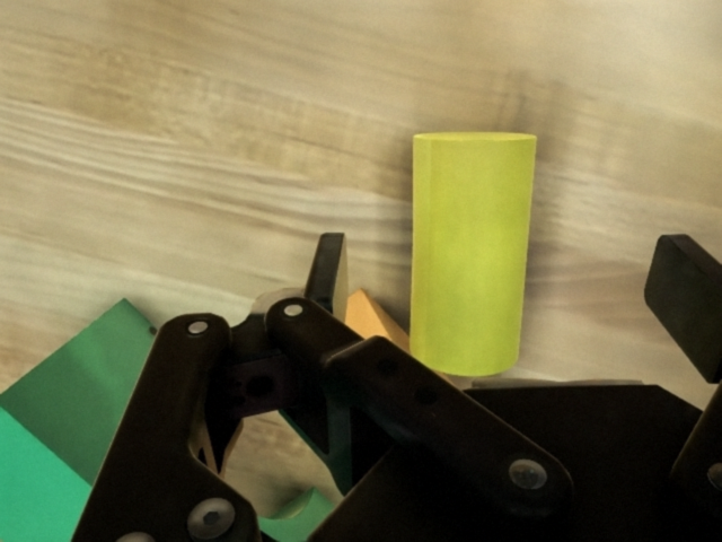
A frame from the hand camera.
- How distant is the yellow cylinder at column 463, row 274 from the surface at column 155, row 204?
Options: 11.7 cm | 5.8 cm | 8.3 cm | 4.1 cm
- 11.7 cm
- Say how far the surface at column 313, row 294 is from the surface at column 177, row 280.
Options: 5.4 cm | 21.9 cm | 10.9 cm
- 10.9 cm
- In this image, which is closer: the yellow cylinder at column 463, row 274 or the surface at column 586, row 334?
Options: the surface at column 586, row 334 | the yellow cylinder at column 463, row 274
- the yellow cylinder at column 463, row 274
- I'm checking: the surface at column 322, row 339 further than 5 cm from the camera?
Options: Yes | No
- Yes
